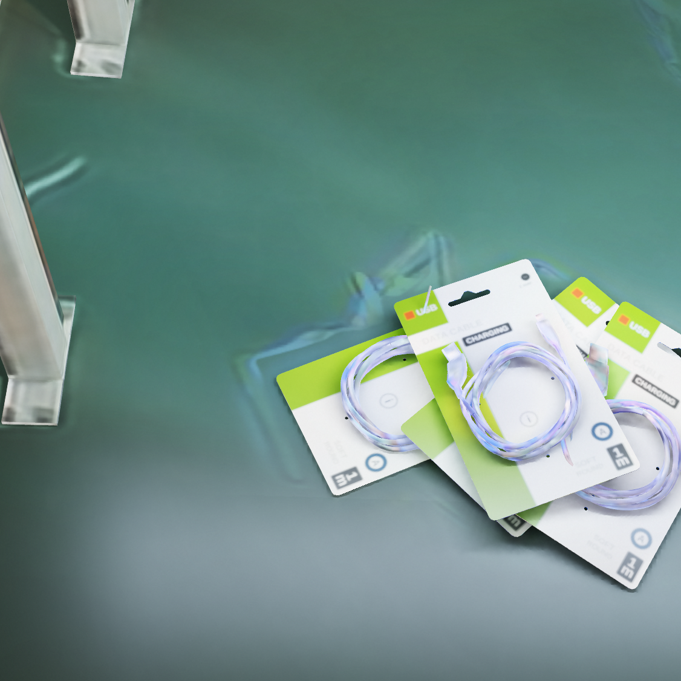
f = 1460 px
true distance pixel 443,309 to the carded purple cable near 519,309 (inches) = 2
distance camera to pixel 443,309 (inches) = 38
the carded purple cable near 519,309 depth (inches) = 38
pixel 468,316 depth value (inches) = 38
